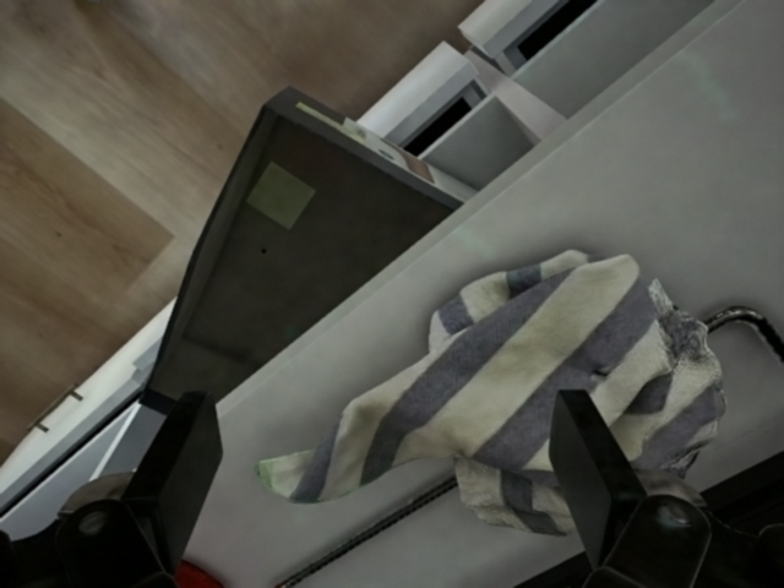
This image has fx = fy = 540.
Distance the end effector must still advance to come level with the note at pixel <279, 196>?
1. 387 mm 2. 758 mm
1
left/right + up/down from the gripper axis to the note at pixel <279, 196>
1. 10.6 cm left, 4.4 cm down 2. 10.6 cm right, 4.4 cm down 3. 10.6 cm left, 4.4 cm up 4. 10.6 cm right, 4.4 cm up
1
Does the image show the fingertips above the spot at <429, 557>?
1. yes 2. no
1
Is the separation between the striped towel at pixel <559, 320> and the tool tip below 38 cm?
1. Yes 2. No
1
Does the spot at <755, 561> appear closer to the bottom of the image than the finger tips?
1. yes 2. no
1
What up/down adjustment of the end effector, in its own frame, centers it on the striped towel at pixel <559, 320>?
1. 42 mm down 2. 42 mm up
1
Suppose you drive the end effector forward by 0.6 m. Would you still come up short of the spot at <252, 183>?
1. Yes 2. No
2
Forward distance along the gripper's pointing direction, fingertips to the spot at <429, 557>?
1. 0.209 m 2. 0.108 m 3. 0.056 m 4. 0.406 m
1
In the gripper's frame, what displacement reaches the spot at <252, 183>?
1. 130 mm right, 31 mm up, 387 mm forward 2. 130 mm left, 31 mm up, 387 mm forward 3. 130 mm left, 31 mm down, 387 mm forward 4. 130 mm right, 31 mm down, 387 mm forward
3
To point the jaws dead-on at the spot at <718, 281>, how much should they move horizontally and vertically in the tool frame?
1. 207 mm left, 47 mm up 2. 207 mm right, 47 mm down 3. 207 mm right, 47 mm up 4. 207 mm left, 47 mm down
2
